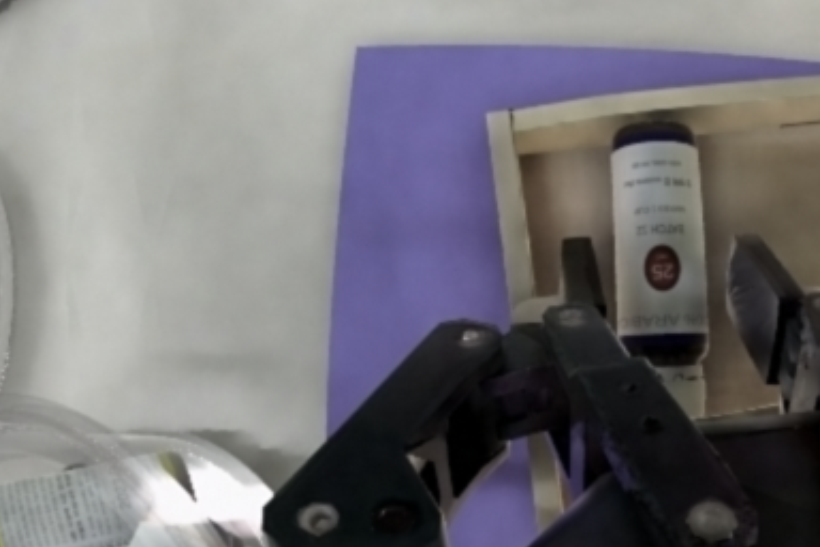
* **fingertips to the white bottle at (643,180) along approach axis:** 0.012 metres
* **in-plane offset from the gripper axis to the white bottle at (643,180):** left: 0.003 metres, up: 0.020 metres
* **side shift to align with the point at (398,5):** left: 0.075 metres
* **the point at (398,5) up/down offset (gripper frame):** up: 0.061 metres
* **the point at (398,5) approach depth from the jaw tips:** 0.073 metres
